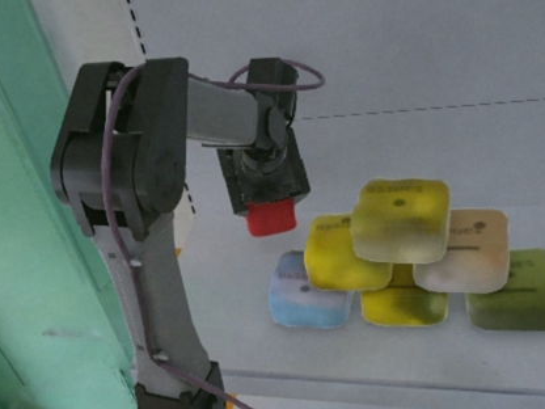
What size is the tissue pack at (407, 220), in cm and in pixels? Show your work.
Physical span ~ 10.6 cm
Edges: (351, 220), (449, 220)
Span in the image = 449 - 351 = 98 px
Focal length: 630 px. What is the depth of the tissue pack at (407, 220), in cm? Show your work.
Distance from the camera = focal length * physical span / span in the image = 630 * 10.6 / 98 = 68.1 cm
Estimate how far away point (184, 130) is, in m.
0.514
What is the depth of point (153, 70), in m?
0.494
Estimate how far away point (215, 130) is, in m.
0.610
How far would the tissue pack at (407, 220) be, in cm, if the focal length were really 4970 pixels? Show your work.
Distance from the camera = focal length * physical span / span in the image = 4970 * 10.6 / 98 = 537.6 cm
